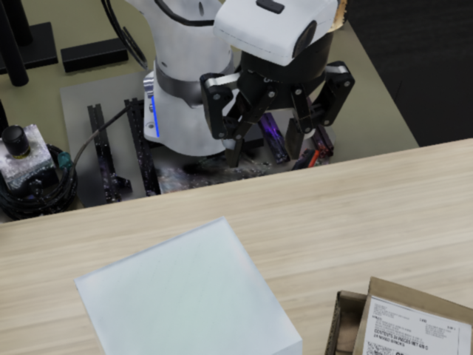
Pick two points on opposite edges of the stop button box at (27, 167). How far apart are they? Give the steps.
Actual span ≈ 11.5 cm
Opposite edges: (8, 126), (40, 195)
Apparent span = sqrt((40 - 8)^2 + (195 - 126)^2) = 76 px
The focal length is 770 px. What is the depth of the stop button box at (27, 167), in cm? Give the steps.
Distance = focal length * actual span / apparent span = 770 * 11.5 / 76 = 116.5 cm
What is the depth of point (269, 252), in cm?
95.6
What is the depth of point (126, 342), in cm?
70.0
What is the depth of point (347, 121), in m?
1.312
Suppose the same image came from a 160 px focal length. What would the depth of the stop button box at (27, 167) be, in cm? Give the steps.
Distance = focal length * actual span / apparent span = 160 * 11.5 / 76 = 24.2 cm
